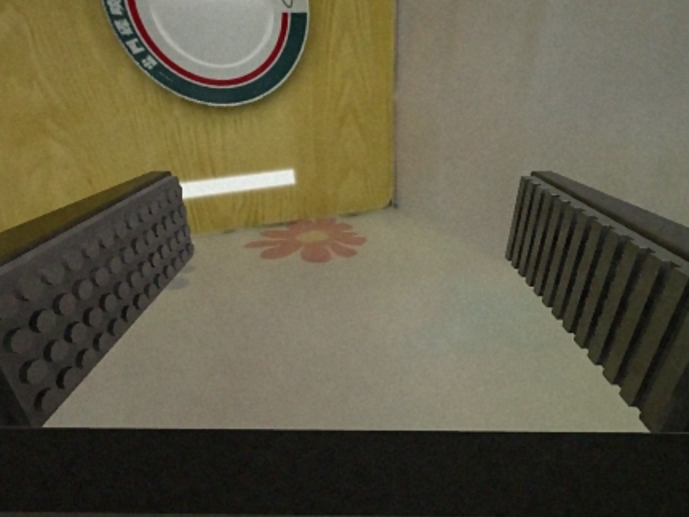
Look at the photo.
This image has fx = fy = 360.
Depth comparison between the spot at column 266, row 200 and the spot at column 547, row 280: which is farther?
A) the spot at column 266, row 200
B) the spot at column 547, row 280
A)
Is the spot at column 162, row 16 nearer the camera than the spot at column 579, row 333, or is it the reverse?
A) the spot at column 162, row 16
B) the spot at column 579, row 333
B)
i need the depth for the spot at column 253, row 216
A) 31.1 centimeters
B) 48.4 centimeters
B)
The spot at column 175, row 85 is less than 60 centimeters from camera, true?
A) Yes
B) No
A)
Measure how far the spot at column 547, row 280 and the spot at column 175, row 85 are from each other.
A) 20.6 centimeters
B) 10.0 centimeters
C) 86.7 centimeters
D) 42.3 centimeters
D)
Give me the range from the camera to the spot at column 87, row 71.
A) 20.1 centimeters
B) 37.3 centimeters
B)
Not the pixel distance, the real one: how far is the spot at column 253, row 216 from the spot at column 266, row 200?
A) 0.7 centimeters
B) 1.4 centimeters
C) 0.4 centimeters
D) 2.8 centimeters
D)
